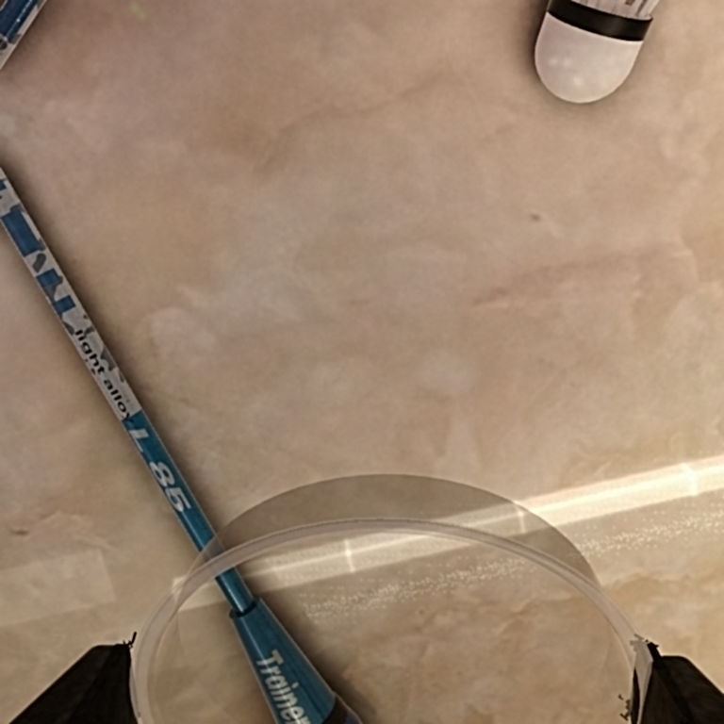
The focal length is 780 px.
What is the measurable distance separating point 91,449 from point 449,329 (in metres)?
0.116

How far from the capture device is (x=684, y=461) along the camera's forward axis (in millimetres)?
255

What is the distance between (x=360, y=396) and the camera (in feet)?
0.792

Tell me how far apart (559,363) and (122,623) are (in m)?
0.165

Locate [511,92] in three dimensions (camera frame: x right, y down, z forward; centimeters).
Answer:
(4.3, -7.7, 22.2)

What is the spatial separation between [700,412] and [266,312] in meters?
0.143

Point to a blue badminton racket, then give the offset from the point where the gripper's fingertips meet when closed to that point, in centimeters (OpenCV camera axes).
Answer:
(91, 347), offset (-7.9, -4.5, 11.9)

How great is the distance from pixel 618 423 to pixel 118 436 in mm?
158

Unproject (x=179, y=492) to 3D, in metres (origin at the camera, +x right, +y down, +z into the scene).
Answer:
(-0.054, 0.039, 0.229)

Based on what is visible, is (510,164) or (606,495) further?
(606,495)

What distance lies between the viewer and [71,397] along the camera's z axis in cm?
23.5

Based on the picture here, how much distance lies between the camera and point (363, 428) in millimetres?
244

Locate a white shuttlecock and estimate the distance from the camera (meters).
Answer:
(580, 69), 0.198 meters

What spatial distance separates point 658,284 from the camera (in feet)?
0.785

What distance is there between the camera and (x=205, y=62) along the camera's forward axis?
213 mm

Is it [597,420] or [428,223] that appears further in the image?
[597,420]

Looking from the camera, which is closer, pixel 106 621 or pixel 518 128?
pixel 518 128

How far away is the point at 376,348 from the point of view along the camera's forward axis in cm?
23.8

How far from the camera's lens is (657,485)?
0.843 ft
